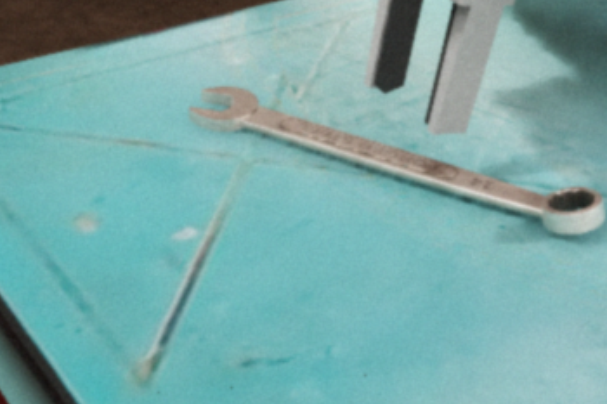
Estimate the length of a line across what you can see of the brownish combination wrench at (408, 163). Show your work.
Actual size: about 15.8 cm
Endpoints: (224, 110), (603, 219)
Size in pixels = sqrt((603 - 224)^2 + (219 - 110)^2) = 394 px
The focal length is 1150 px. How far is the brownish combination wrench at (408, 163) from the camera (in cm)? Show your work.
Distance = focal length * actual size / size in pixels = 1150 * 15.8 / 394 = 46.1 cm
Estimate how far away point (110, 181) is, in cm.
45.0
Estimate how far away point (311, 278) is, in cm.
39.7
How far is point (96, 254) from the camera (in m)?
0.41
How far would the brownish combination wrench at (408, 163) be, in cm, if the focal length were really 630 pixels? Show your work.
Distance = focal length * actual size / size in pixels = 630 * 15.8 / 394 = 25.3 cm
